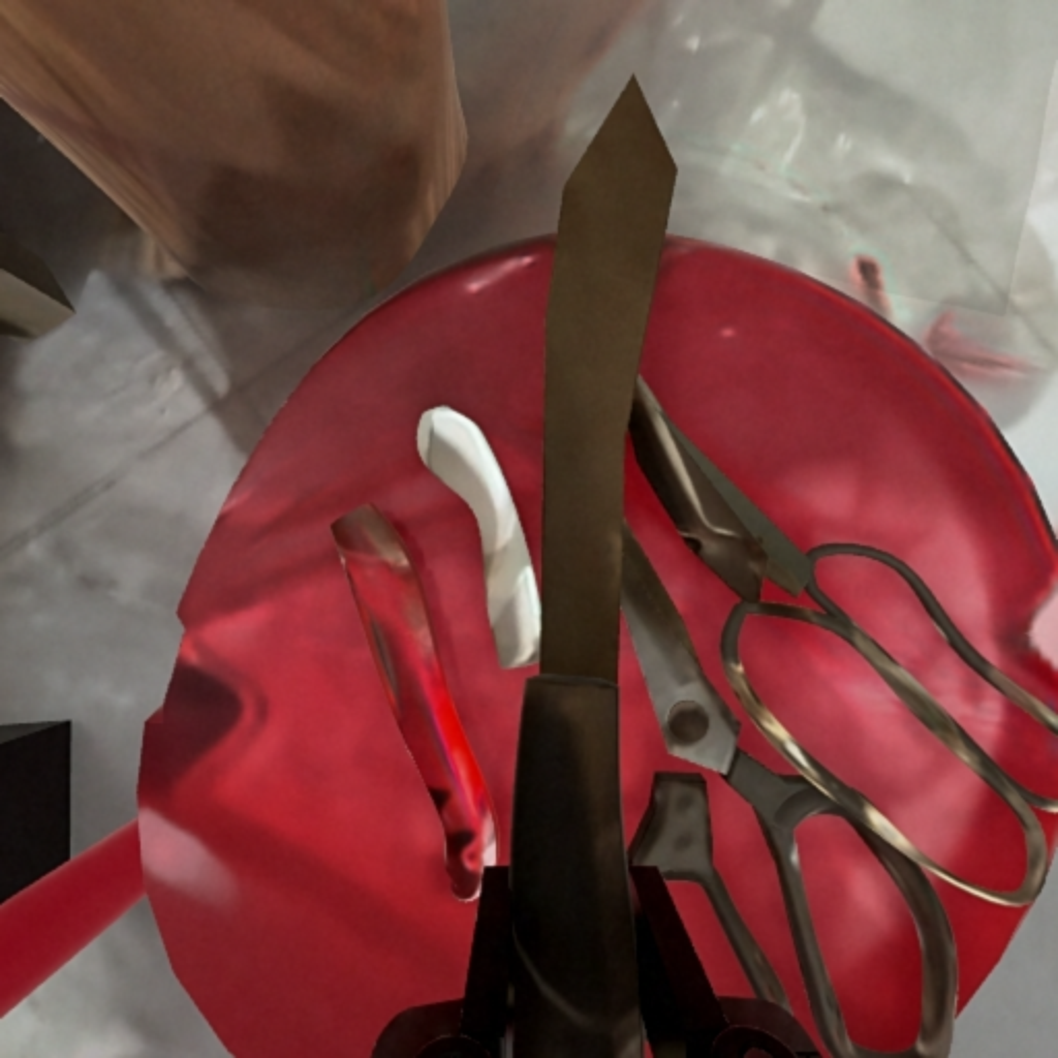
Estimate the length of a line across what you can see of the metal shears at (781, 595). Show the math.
Physical size: about 19.2 cm
Edges: (630, 442), (1047, 865)
Size in pixels = sqrt((1047 - 630)^2 + (865 - 442)^2) = 594 px
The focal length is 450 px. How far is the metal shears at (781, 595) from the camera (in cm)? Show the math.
Distance = focal length * physical size / size in pixels = 450 * 19.2 / 594 = 14.5 cm
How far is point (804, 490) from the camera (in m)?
0.171
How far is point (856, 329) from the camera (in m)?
0.172
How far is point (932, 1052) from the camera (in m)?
0.144
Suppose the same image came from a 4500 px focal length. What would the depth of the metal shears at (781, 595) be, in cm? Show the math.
Distance = focal length * physical size / size in pixels = 4500 * 19.2 / 594 = 145.5 cm
